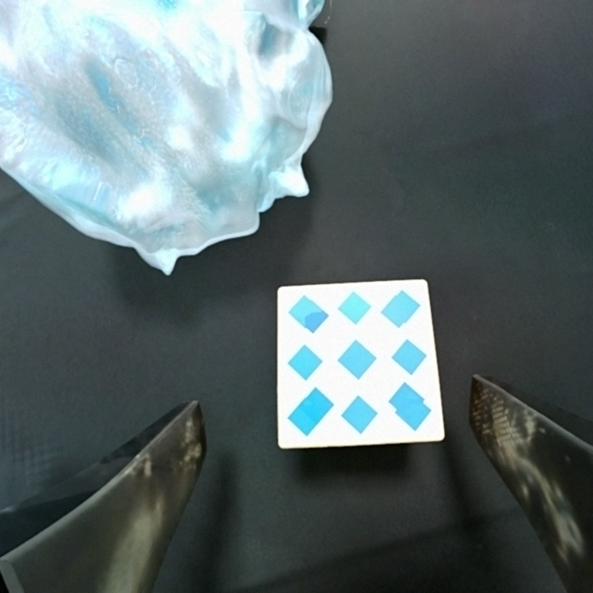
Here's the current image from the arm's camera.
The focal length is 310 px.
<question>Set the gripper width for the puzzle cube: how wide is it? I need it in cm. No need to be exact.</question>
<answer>6 cm.</answer>
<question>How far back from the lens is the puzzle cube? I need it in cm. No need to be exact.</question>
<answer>11 cm.</answer>
